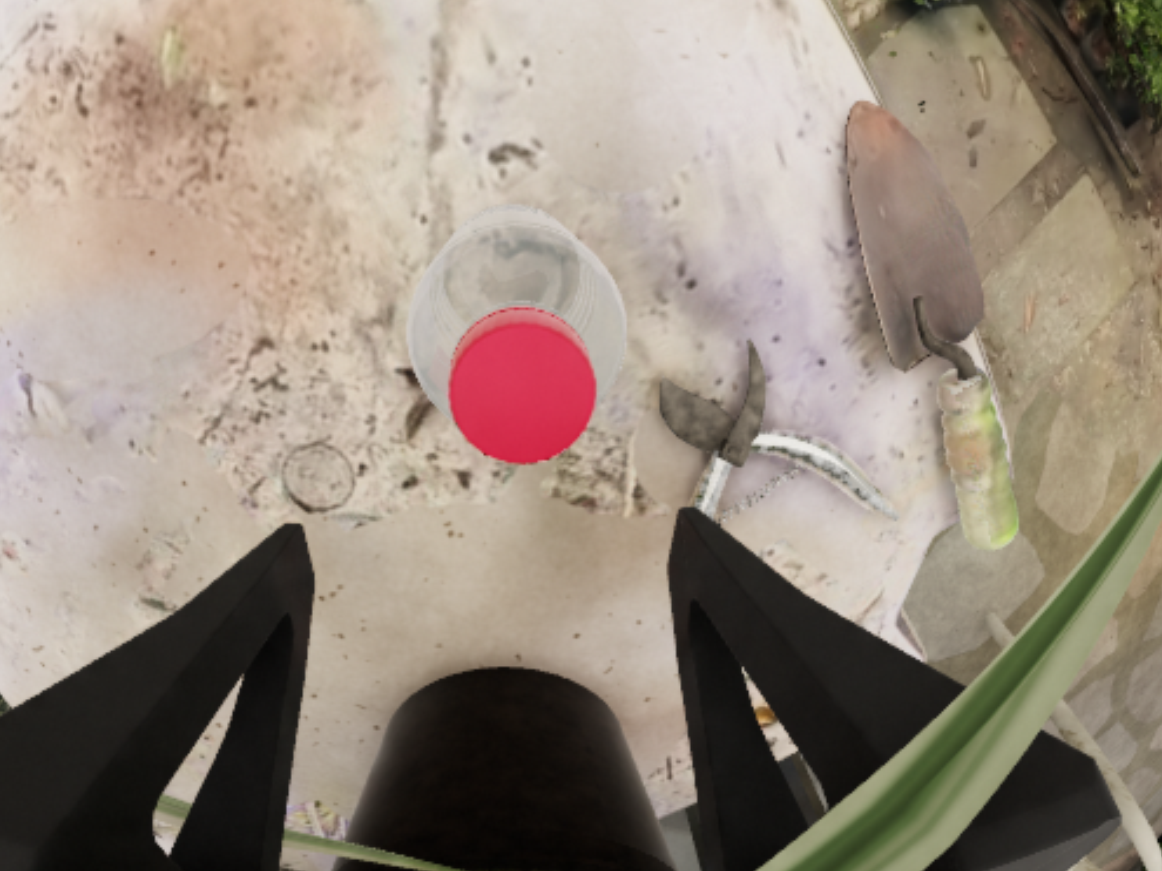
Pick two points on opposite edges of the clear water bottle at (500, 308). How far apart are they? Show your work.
Real span ≈ 5.8 cm
Endpoints: (408, 316), (621, 299)
Apparent span = √((621 − 408)² + (316 − 299)²) = 214 px
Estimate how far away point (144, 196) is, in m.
0.33
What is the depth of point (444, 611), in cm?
38.9
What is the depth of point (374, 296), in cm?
34.2
